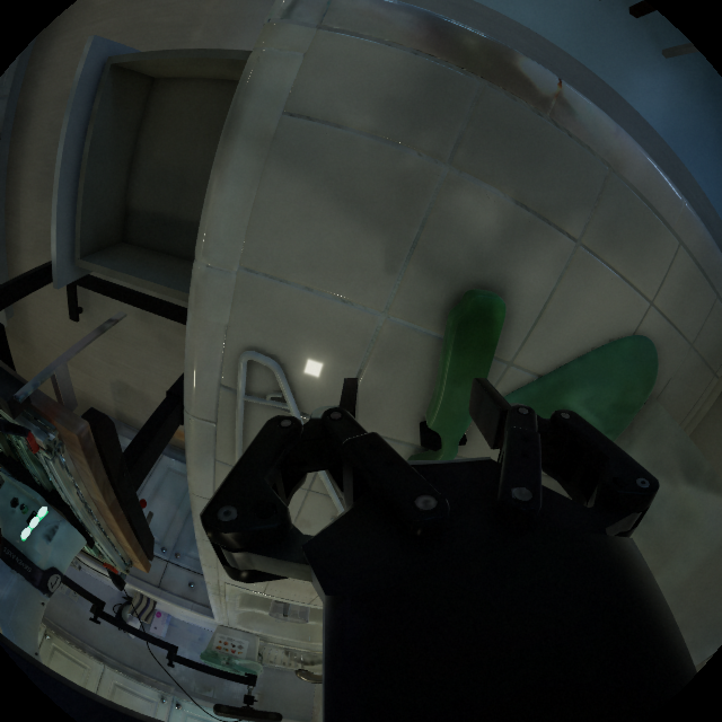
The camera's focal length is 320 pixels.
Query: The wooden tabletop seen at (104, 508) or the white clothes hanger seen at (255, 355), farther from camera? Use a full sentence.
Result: When the wooden tabletop seen at (104, 508) and the white clothes hanger seen at (255, 355) are compared by camera distance, the farther is the wooden tabletop.
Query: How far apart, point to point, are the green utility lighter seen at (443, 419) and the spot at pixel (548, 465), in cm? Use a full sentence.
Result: The 3D distance between the green utility lighter seen at (443, 419) and the spot at pixel (548, 465) comes to 12.8 cm.
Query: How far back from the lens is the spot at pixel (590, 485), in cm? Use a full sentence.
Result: The range from the camera to the spot at pixel (590, 485) is 9.5 cm.
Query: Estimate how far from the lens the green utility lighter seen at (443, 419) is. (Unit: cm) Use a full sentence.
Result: The green utility lighter seen at (443, 419) lies at roughly 24.3 cm from the camera.
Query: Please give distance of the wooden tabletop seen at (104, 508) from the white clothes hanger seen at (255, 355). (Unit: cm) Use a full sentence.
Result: The segment joining the wooden tabletop seen at (104, 508) and the white clothes hanger seen at (255, 355) has a length of 43.4 cm.
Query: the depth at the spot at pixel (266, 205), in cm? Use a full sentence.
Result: In this image, the depth of the spot at pixel (266, 205) is roughly 18.4 cm.
